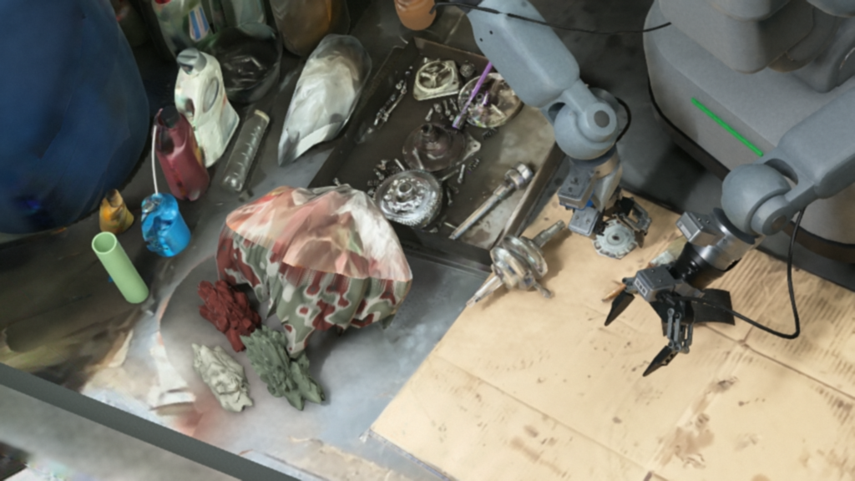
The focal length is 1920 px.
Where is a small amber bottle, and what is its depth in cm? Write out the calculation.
Location: (114, 211)
Edges: (102, 199), (122, 232)
Size in the image = sqrt((122 - 102)^2 + (232 - 199)^2) = 39 px
Real size: about 7.0 cm
Depth = focal length * real size / size in the image = 1920 * 7.0 / 39 = 344.6 cm
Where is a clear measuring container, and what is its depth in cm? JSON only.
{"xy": [256, 118], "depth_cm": 341.0}
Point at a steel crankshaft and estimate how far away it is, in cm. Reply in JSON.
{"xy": [520, 263], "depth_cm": 306.1}
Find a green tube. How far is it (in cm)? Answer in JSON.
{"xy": [133, 291], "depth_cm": 325.4}
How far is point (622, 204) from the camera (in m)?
3.02
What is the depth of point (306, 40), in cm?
347.3
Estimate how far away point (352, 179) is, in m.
3.33
